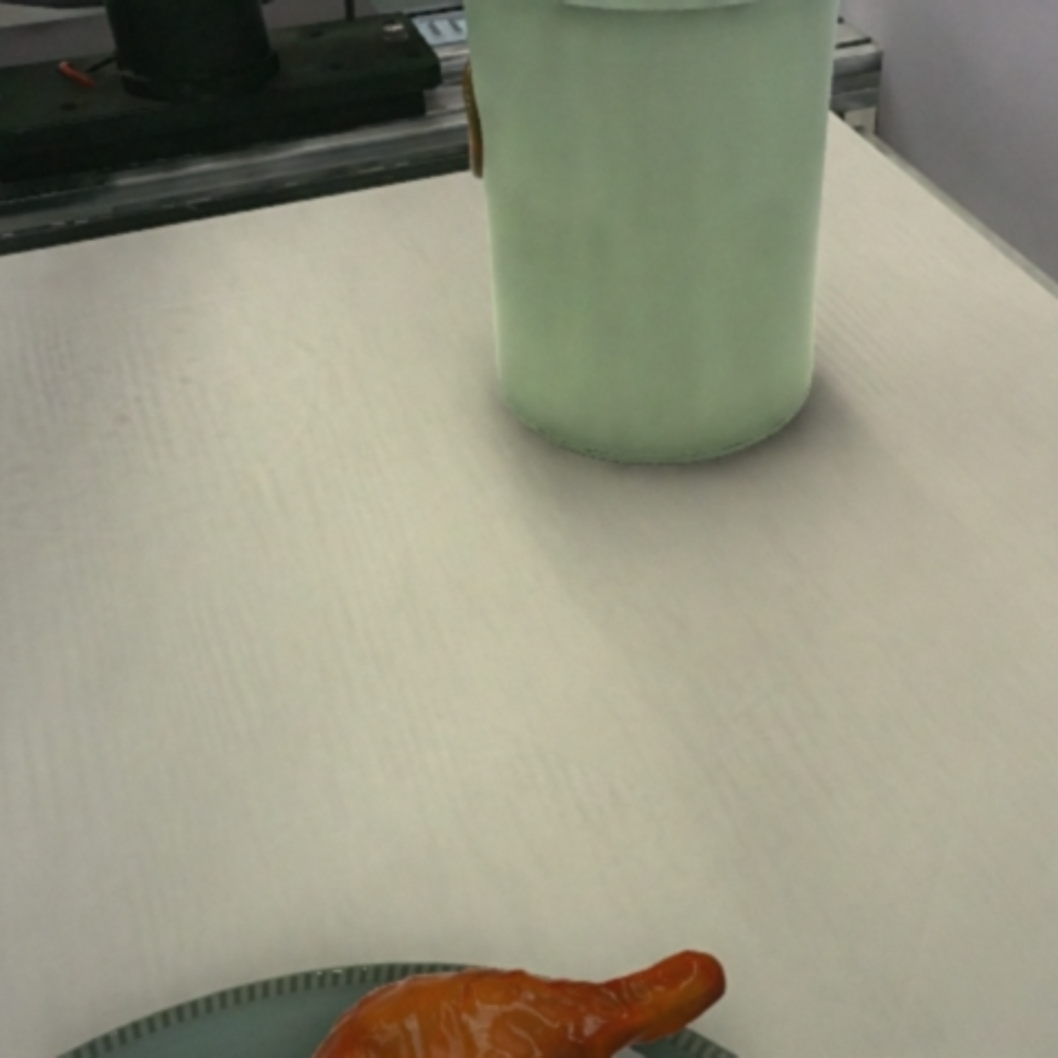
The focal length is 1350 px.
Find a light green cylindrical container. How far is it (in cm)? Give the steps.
Location: (677, 228)
Edges: (487, 232), (819, 232)
Apparent span = 819 - 487 = 332 px
True span: about 9.9 cm
Distance = focal length * true span / apparent span = 1350 * 9.9 / 332 = 40.3 cm
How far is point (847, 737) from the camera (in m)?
0.341
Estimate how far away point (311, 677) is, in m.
0.354
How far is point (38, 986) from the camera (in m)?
0.287
